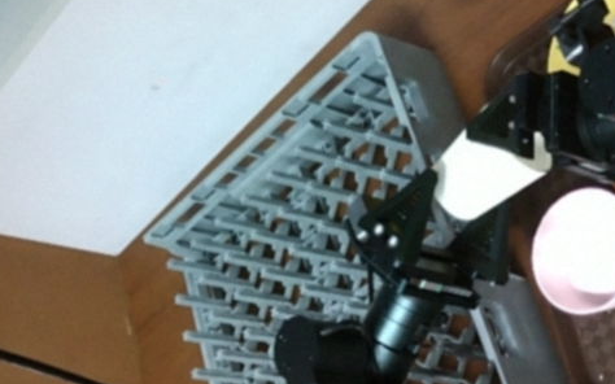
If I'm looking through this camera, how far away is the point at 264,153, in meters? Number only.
1.52
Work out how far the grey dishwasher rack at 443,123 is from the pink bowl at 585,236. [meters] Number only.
0.21
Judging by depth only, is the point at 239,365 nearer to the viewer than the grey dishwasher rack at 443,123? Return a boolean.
false
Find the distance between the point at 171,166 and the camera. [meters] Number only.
1.71
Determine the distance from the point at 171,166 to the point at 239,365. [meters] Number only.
0.30
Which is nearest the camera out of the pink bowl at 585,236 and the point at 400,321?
point at 400,321
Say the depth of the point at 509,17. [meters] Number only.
1.36
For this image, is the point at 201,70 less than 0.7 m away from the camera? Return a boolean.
false
